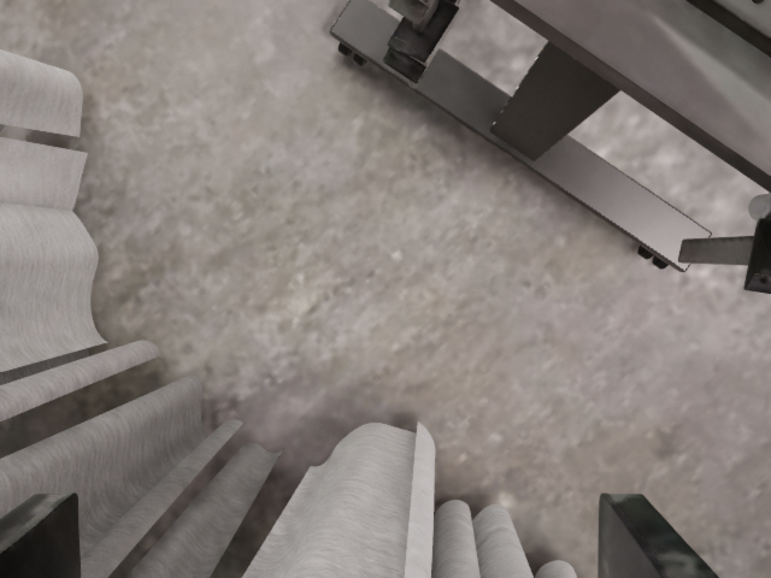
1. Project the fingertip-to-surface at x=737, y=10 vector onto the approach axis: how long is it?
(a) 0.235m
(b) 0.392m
a
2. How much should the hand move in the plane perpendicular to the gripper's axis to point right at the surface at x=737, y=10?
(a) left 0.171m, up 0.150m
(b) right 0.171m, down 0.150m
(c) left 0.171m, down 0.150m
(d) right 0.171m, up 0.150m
d
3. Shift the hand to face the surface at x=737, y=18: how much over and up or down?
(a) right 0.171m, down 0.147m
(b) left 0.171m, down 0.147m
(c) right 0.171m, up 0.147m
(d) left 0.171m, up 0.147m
c
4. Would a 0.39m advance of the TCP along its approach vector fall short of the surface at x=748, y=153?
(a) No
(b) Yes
a
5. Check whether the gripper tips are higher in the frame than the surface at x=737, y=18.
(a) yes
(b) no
b
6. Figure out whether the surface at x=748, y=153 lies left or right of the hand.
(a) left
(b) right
b
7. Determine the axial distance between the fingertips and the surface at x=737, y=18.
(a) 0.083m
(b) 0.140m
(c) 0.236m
c
